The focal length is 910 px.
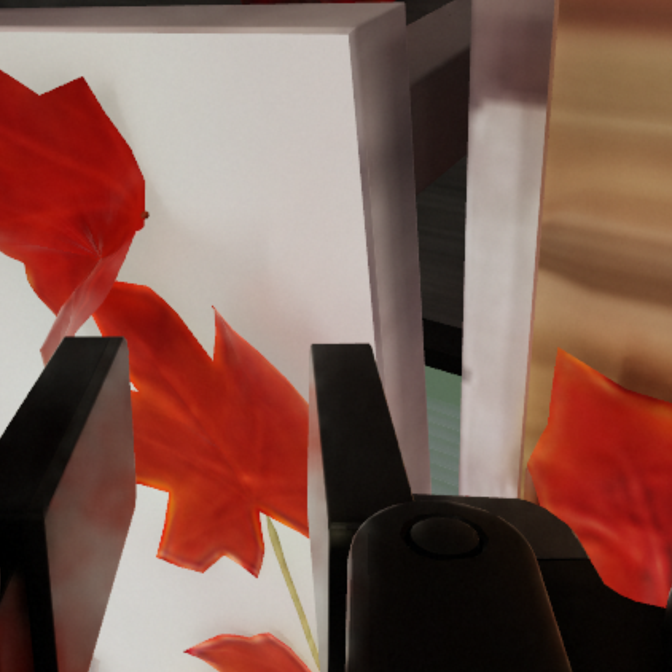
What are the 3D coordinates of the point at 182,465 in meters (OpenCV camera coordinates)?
(-0.049, 0.041, 0.287)

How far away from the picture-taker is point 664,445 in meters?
0.17

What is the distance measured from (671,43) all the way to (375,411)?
101 millimetres

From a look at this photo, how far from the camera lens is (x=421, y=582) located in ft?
0.17

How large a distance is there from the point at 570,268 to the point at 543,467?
0.134 feet

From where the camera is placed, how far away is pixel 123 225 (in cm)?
23.6

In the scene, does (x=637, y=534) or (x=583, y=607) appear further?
(x=637, y=534)

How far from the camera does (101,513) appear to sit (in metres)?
0.08

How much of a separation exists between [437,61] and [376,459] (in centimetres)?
25.9

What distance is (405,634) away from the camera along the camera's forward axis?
0.05m

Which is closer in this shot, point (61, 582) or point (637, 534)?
point (61, 582)

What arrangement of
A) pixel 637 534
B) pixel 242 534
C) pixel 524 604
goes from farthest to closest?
pixel 242 534
pixel 637 534
pixel 524 604

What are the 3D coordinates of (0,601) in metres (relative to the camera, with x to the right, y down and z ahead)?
(-0.022, 0.018, 0.059)

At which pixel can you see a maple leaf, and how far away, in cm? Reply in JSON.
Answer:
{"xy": [83, 215], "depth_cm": 23.8}

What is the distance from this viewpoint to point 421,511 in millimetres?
61

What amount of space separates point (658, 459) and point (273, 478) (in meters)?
0.12

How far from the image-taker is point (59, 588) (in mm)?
69

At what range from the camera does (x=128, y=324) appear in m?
0.26
